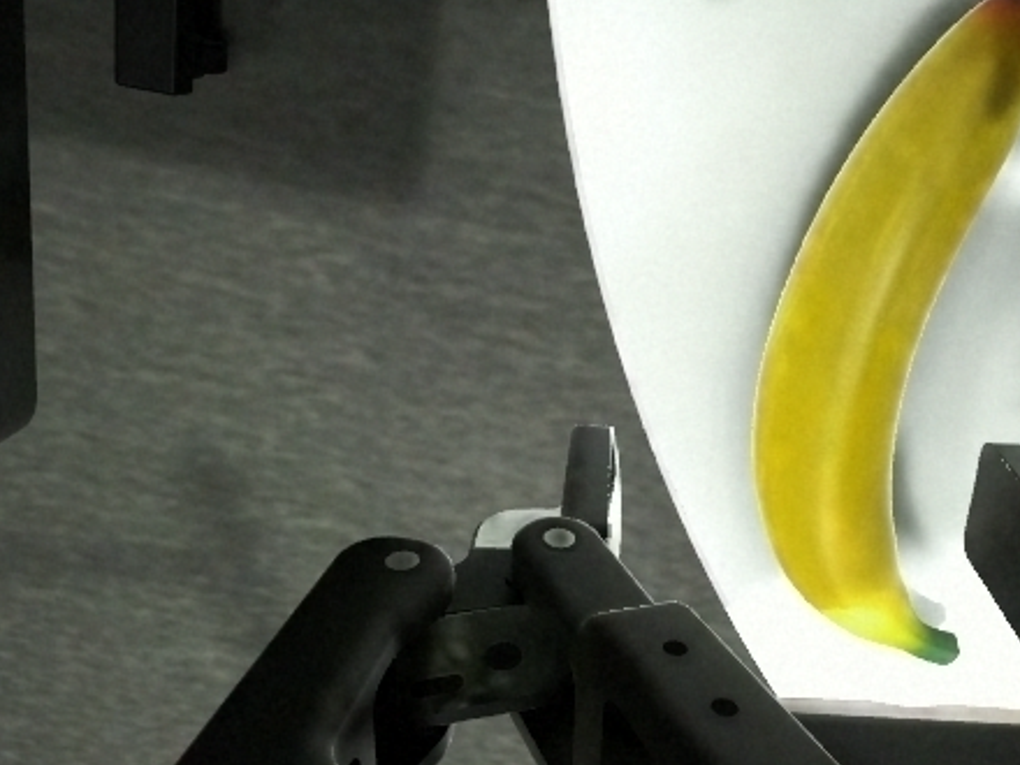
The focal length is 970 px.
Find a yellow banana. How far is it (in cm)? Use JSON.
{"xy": [923, 156], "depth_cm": 22.7}
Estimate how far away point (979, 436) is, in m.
0.284
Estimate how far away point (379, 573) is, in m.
0.113
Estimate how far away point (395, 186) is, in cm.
100.3
